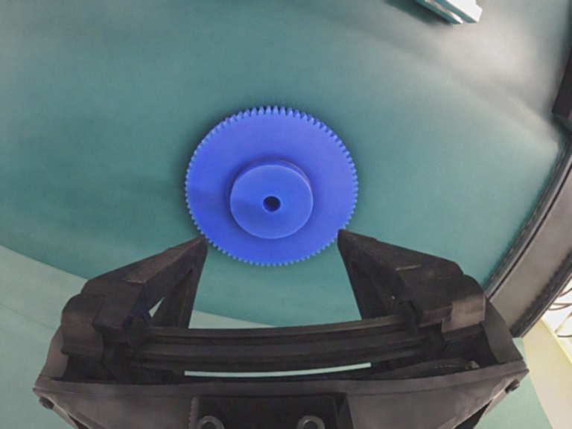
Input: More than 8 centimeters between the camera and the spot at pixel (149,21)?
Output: yes
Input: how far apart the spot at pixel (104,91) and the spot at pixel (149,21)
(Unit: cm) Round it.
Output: about 6 centimeters
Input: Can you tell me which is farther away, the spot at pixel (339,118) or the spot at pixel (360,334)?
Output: the spot at pixel (339,118)
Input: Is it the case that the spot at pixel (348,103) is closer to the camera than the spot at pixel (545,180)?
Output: yes
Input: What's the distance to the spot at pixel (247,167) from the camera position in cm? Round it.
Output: about 19 centimeters
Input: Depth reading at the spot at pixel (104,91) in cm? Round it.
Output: about 17 centimeters
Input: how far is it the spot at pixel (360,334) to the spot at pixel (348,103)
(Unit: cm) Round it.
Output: about 15 centimeters
